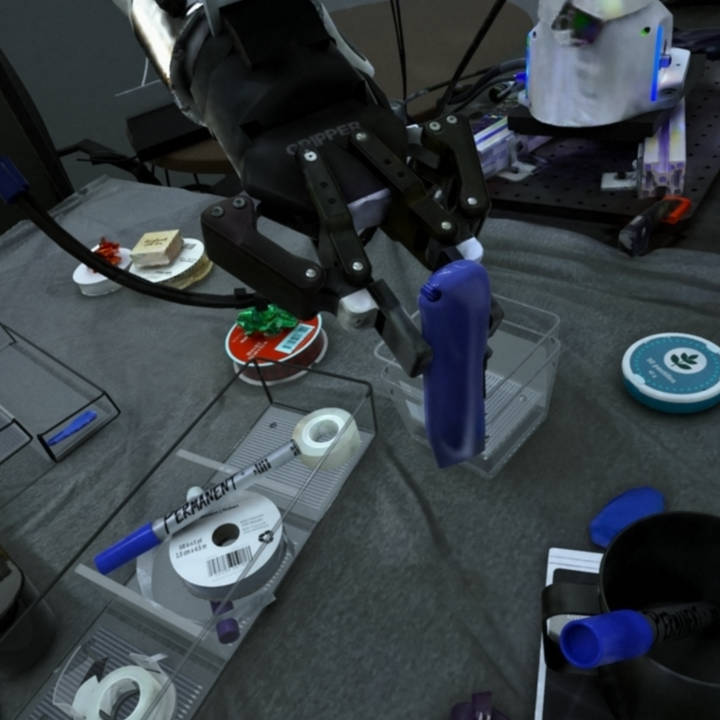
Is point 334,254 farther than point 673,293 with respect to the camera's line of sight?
No

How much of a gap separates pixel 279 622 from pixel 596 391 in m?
0.30

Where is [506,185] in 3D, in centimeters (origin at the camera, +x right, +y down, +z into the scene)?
(17.7, -21.1, 79.5)

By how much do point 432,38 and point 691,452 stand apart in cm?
121.7

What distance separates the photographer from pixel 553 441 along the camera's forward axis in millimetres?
511

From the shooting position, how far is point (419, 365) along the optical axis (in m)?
0.26

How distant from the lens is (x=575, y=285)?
2.124 feet

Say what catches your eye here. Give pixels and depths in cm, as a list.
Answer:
- clear divided tray (31, 407): 67.6 cm
- marker (180, 517): 46.4 cm
- teal round tin (647, 367): 52.1 cm
- clear bin (538, 390): 47.9 cm
- white tape roll (100, 710): 39.8 cm

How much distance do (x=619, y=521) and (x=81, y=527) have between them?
424 mm

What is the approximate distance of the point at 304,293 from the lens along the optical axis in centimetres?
25.9

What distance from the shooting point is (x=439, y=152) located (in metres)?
0.30

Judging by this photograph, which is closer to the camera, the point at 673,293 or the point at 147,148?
the point at 673,293

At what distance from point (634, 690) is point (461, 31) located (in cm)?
140.8

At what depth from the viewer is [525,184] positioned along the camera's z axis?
78.8 cm

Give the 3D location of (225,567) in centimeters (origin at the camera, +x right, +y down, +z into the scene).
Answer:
(-9.1, 14.1, 44.4)

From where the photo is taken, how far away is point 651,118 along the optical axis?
717 millimetres

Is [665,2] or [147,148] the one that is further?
[147,148]

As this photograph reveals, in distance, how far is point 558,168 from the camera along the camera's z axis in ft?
2.62
